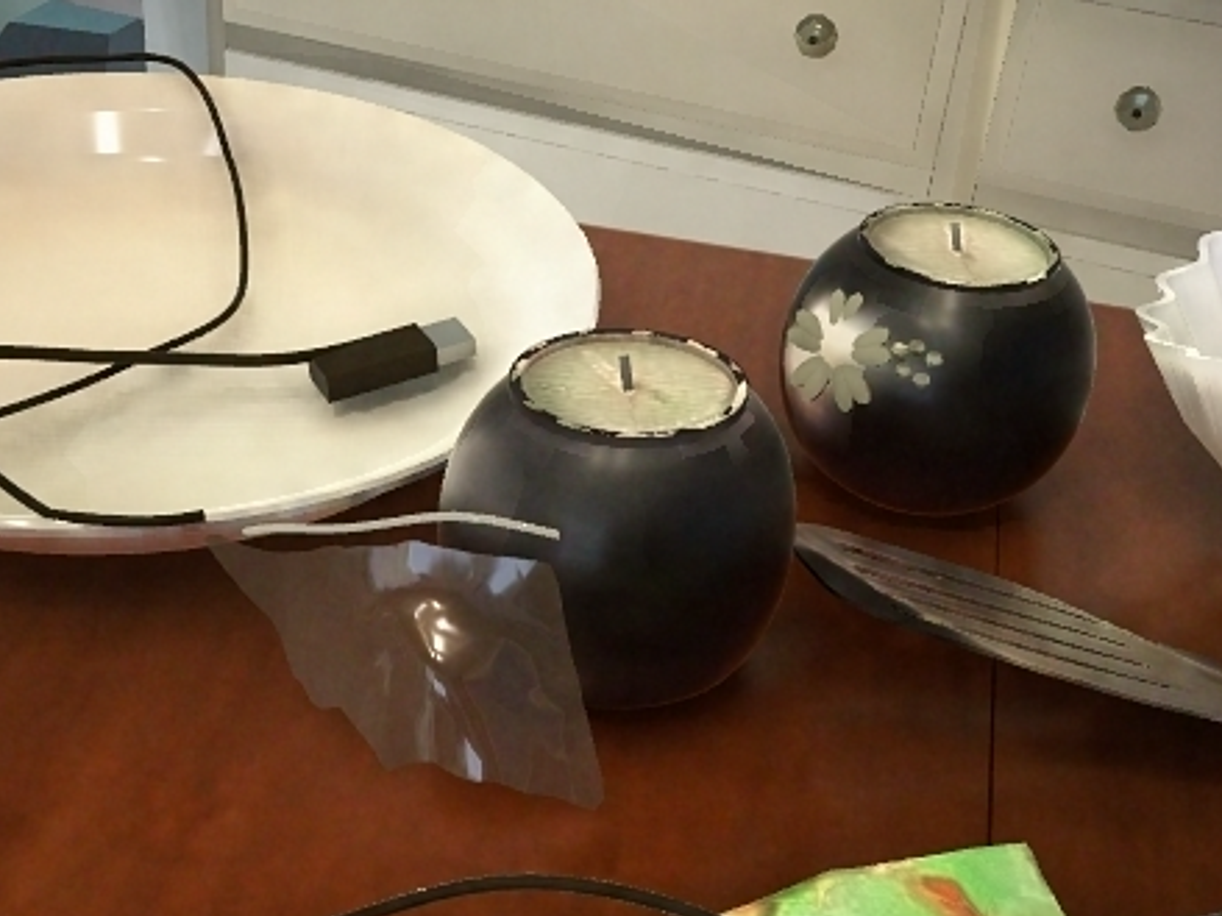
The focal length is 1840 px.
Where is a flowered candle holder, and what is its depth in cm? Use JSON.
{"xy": [945, 368], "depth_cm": 37.6}
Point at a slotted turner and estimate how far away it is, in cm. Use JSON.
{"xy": [964, 616], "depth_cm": 33.6}
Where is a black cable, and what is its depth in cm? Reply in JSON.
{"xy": [424, 357], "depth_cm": 41.9}
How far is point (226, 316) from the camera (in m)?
0.441
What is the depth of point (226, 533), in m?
0.358
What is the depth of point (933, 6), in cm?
143.9
